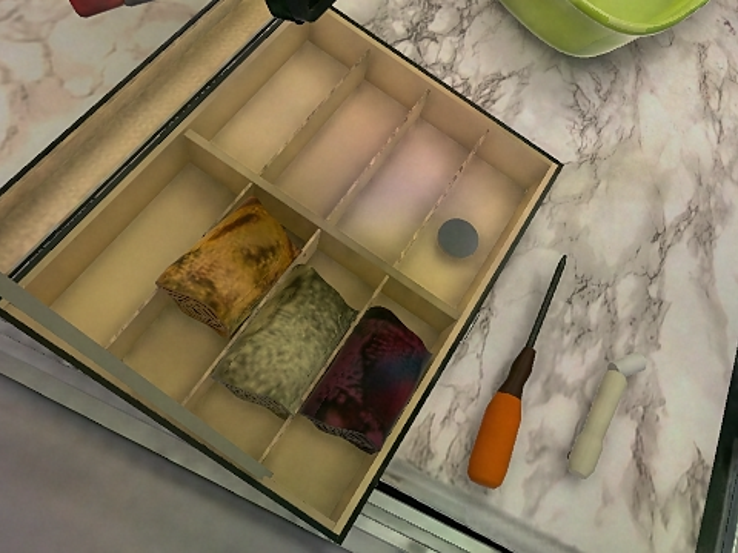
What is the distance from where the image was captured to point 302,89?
0.49m

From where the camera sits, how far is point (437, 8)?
0.55 m

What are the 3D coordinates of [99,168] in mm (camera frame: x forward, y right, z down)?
(378, -173, -70)

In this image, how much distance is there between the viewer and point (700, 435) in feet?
1.49

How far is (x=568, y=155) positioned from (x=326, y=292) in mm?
291

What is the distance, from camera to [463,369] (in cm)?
43.8

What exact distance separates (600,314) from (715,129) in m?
0.26

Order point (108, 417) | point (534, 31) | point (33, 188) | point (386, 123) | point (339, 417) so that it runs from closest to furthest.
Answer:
point (339, 417) < point (33, 188) < point (108, 417) < point (386, 123) < point (534, 31)

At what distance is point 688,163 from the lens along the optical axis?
21.54 inches

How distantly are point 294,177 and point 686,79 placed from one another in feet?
1.42

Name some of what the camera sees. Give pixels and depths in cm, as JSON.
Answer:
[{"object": "rolled grey-green tie", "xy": [317, 324], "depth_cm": 36.1}, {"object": "rolled golden-orange patterned tie", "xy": [226, 291], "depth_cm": 35.6}]

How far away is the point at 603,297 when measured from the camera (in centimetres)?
48.1

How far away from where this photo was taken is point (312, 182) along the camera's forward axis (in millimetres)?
460

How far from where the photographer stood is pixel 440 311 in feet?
1.32

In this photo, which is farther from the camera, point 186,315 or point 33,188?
point 186,315

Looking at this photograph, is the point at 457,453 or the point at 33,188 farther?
the point at 457,453

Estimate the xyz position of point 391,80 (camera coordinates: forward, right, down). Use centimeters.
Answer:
(48.3, 1.9, -16.5)

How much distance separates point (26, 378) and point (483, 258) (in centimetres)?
35.7
